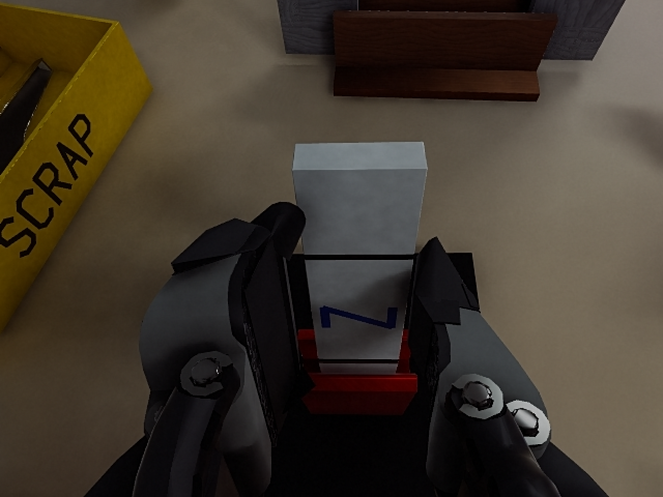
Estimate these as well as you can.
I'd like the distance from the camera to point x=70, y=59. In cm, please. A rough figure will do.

I'd estimate 36 centimeters.

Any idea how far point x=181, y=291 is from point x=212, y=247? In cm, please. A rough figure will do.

I'd say 1 centimeter.

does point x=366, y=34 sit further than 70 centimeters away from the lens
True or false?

False.

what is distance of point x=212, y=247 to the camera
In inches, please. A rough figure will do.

The depth is 4 inches.

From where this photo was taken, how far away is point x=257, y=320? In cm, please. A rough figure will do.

Looks like 10 centimeters.

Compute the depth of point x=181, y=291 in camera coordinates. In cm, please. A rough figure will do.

Close to 9 centimeters.

